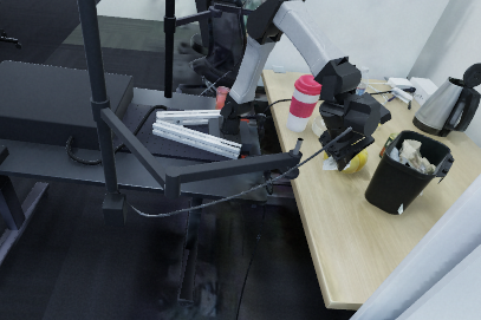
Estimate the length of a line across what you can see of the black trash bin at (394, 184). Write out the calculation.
True size ≈ 24.0 cm
Opposite edges: (390, 213), (428, 136)
Size in pixels = √((428 - 390)² + (213 - 136)²) = 86 px
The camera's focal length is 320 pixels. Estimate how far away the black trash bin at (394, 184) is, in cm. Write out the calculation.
Depth = focal length × true size / size in pixels = 320 × 24.0 / 86 = 89.3 cm
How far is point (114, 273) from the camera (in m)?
1.523
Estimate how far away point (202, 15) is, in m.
1.240
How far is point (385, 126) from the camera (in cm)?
122.9
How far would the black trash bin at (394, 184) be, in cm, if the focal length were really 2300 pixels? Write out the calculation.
Depth = focal length × true size / size in pixels = 2300 × 24.0 / 86 = 641.9 cm
